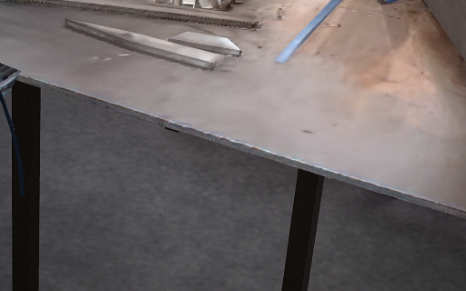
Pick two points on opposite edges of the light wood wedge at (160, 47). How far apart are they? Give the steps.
Physical span ~ 42.6 cm
Endpoints: (64, 22), (221, 63)
Span in pixels = sqrt((221 - 64)**2 + (63 - 22)**2) = 162 px
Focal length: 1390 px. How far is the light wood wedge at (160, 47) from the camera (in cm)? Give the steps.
Depth = focal length * physical span / span in pixels = 1390 * 42.6 / 162 = 365.5 cm
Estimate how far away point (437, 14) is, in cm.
369.7
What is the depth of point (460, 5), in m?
3.535
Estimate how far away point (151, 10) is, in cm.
357.3
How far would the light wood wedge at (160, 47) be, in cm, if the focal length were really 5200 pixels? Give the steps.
Depth = focal length * physical span / span in pixels = 5200 * 42.6 / 162 = 1367.4 cm
